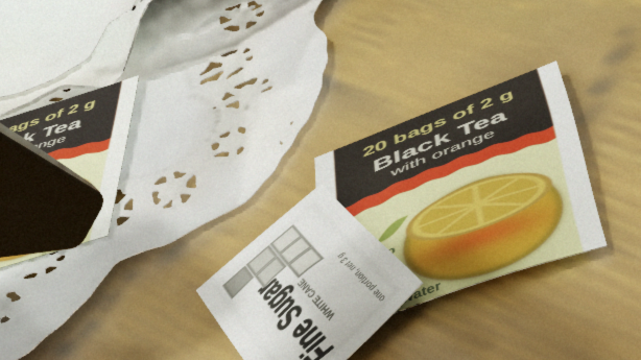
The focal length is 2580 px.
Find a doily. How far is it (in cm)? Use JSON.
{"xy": [90, 73], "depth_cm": 63.0}
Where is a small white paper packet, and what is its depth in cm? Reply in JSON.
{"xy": [281, 303], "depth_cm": 52.0}
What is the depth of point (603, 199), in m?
0.51
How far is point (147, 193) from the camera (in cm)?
58.0
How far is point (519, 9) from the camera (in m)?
0.58
